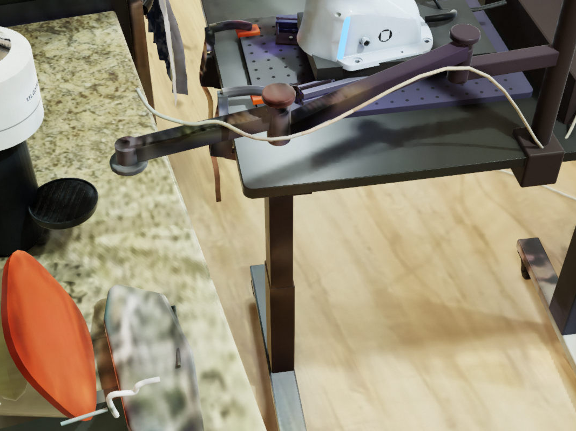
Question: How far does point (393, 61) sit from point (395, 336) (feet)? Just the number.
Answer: 3.1

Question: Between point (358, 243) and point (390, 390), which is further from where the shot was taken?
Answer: point (358, 243)

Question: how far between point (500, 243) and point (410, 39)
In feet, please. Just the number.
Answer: 3.7

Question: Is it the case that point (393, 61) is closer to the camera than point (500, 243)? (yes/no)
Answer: yes

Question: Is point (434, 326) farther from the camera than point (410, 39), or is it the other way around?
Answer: point (434, 326)

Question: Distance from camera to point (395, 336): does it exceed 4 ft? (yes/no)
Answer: yes

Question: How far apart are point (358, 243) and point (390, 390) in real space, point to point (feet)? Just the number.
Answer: 1.6

